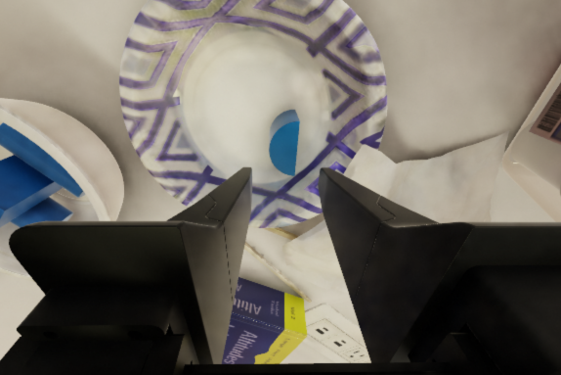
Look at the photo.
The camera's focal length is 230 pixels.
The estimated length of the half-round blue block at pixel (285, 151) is 41 millimeters.
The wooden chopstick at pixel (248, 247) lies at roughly 230 millimeters from the camera.
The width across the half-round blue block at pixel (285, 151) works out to 18 millimeters.
